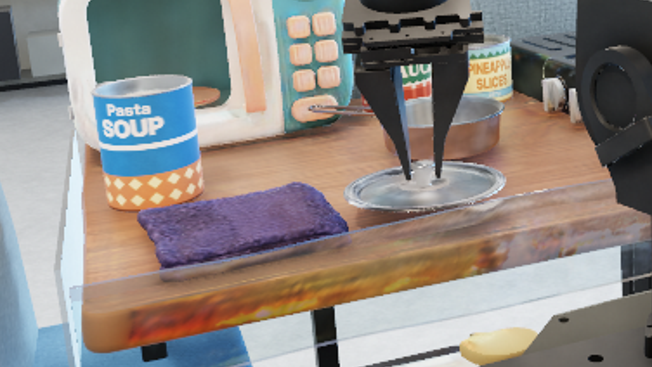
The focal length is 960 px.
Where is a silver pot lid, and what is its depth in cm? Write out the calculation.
Location: (425, 186)
Edges: (343, 192), (506, 178)
Size in pixels = √((506 − 343)² + (192 − 178)²) = 164 px
Physical size ≈ 9.9 cm
Distance from the camera = focal length × physical size ÷ size in pixels = 960 × 9.9 ÷ 164 = 58.0 cm
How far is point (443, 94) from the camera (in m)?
0.55
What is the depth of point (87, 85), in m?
0.73
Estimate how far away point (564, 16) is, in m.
1.01
